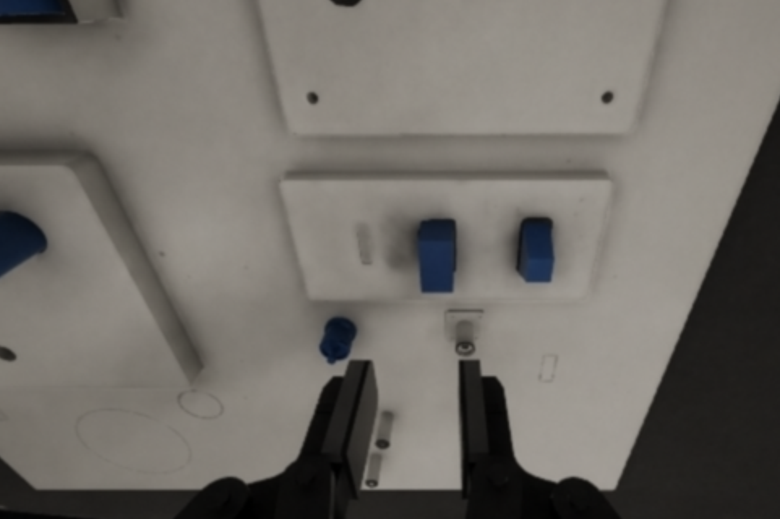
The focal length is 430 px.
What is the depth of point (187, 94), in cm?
14.0
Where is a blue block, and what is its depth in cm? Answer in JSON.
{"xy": [542, 257], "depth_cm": 14.9}
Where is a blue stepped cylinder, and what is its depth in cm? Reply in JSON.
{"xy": [346, 331], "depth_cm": 19.4}
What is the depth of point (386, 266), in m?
0.170
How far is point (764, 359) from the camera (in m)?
0.221
